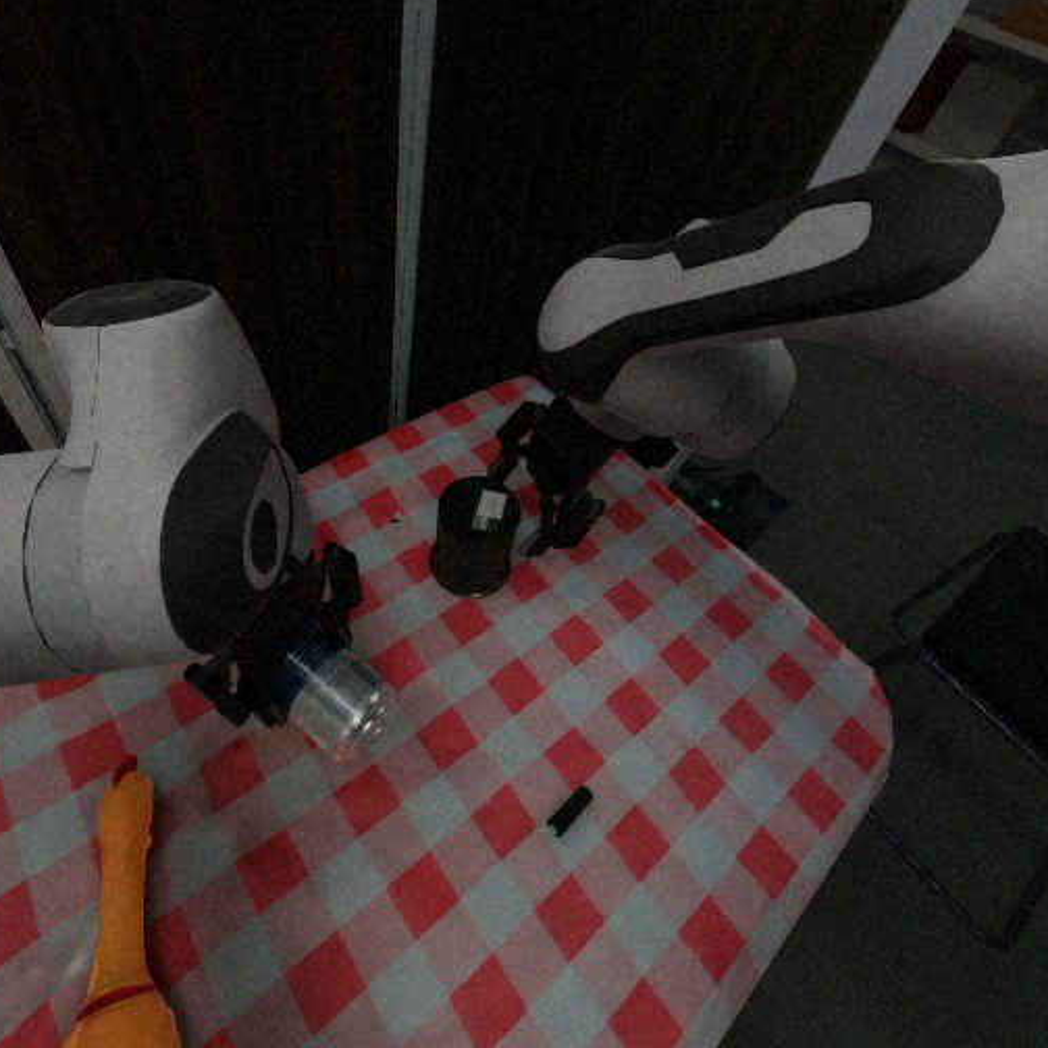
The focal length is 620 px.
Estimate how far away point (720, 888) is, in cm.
50.5
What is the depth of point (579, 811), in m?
0.518
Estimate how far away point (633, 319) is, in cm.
32.8
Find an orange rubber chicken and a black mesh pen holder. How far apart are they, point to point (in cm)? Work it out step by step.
Orange rubber chicken: pixel (109, 1003), depth ≈ 37.3 cm
Black mesh pen holder: pixel (473, 535), depth ≈ 58.7 cm
Gap in the image plane ≈ 32.9 cm
Depth gap = 58.7 - 37.3 = 21.4 cm
Total distance = √(gap in the image plane² + depth gap²) = √(32.9² + 21.4²) = 39.2 cm
